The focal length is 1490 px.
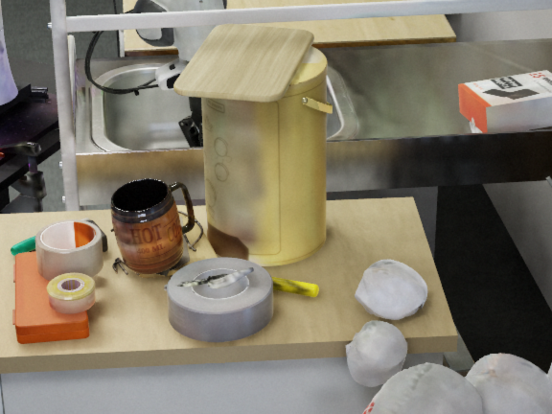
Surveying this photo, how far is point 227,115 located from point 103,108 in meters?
0.635

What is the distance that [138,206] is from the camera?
2.140m

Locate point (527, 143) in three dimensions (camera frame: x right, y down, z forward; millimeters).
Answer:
(409, -104, 2418)

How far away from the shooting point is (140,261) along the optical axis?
6.847 feet

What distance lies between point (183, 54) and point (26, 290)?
0.641 m

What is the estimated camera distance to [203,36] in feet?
8.203

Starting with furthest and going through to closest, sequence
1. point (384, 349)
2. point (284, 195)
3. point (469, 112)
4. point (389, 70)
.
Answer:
point (389, 70), point (469, 112), point (284, 195), point (384, 349)

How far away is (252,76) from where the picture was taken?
2025 millimetres

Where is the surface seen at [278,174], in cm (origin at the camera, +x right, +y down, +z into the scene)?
(0.3, -4.5, 208.2)

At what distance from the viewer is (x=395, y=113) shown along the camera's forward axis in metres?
2.624

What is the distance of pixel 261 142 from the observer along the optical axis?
2.055 m

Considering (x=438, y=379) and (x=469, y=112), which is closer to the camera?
(x=438, y=379)

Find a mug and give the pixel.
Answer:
(149, 231)

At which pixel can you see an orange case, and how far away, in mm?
(30, 315), 1988 mm

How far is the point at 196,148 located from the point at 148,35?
29.6 centimetres

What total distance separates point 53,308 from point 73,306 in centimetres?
3.1

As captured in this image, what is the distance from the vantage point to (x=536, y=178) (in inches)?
96.50

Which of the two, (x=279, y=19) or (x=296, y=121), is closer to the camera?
(x=296, y=121)

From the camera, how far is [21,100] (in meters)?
2.987

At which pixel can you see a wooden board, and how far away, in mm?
[257, 50], 2103 mm

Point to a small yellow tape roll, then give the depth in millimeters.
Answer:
[80, 290], 1992 millimeters
